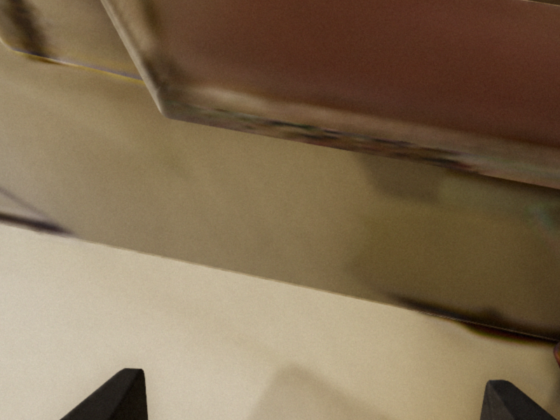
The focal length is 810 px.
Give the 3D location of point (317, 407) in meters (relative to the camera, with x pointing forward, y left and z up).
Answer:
(0.144, -0.007, -0.035)

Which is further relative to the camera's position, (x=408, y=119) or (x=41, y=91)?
(x=41, y=91)

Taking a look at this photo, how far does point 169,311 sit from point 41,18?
2.46 inches

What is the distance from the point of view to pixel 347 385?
0.476 feet

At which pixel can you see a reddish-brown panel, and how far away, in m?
(288, 33), 0.101 m

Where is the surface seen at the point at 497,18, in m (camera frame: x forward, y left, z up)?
(0.101, -0.027, 0.024)

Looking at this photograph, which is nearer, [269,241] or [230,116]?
[230,116]

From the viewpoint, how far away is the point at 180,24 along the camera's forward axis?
0.10 meters

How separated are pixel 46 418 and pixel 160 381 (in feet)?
0.07

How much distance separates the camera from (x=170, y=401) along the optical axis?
14.4cm

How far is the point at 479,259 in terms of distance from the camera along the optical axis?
15.4 cm

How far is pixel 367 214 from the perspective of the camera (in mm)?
158

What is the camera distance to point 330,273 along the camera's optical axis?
0.503 feet

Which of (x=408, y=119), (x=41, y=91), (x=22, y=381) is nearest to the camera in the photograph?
(x=408, y=119)

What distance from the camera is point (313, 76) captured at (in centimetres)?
9.9

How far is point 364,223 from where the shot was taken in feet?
0.52

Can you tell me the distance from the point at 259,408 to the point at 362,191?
0.05 meters
